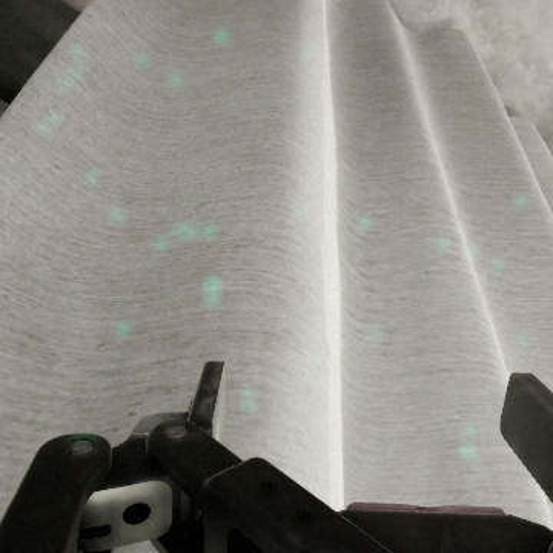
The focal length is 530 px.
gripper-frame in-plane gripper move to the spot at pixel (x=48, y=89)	left 202 mm, up 109 mm
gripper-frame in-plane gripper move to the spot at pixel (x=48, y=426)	left 142 mm, down 65 mm
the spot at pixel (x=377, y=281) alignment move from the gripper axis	right 89 mm, down 89 mm
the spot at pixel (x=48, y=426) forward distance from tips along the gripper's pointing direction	79 mm
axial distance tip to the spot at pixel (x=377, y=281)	423 mm
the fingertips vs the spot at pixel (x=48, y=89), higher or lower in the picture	lower
